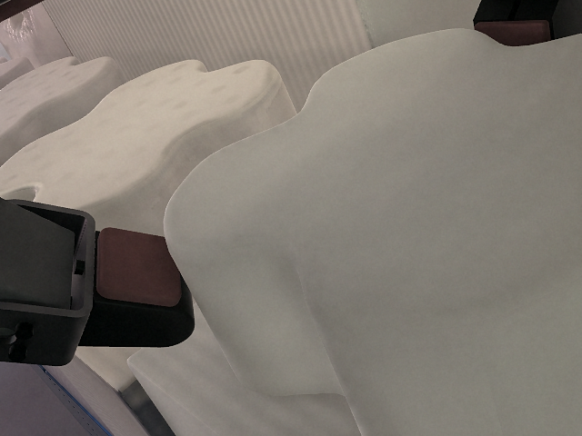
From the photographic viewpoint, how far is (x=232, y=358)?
16.9 centimetres

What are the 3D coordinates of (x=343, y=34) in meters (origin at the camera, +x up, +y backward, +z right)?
(0.074, -0.260, 0.021)

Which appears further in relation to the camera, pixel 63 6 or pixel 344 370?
pixel 63 6

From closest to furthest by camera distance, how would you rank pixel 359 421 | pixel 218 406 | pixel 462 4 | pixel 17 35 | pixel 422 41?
pixel 359 421
pixel 218 406
pixel 422 41
pixel 462 4
pixel 17 35

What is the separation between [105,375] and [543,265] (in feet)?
0.528

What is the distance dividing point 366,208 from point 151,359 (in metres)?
0.098

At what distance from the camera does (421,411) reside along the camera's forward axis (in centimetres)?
11.5

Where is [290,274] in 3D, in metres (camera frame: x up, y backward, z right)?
(-0.012, -0.142, 0.000)

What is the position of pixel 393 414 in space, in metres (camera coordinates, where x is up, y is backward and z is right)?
(-0.036, -0.119, 0.019)

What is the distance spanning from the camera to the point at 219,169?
17.8 cm

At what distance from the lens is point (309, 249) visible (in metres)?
0.132

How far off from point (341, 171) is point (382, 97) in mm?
37

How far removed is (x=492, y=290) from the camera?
105mm

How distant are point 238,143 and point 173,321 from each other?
5.6 cm

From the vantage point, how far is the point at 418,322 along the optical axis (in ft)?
0.345

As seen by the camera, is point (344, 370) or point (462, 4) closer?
point (344, 370)

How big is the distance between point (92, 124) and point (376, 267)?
207mm

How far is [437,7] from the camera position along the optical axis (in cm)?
27.4

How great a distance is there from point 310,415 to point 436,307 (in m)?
0.067

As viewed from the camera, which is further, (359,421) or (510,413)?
(359,421)

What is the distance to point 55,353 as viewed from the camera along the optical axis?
152 millimetres

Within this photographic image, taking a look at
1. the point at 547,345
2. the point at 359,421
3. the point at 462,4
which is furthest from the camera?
the point at 462,4

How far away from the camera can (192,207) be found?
0.165 meters
